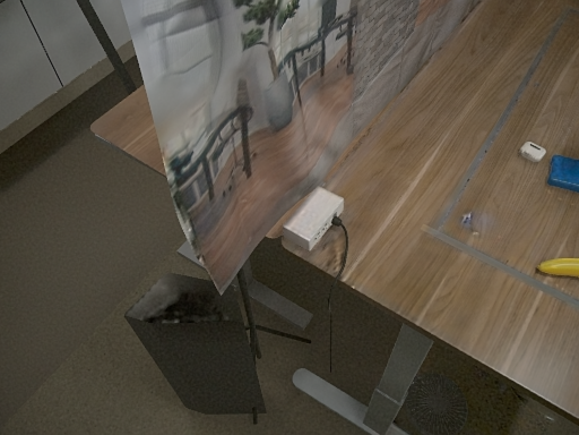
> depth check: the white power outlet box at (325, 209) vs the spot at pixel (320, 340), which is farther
the spot at pixel (320, 340)
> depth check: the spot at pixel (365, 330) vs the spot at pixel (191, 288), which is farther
the spot at pixel (365, 330)
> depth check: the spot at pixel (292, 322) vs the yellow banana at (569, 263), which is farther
the spot at pixel (292, 322)
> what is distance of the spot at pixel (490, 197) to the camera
116.6 cm
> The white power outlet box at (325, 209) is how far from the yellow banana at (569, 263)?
50.8 cm
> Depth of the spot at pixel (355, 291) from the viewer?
104.2 cm
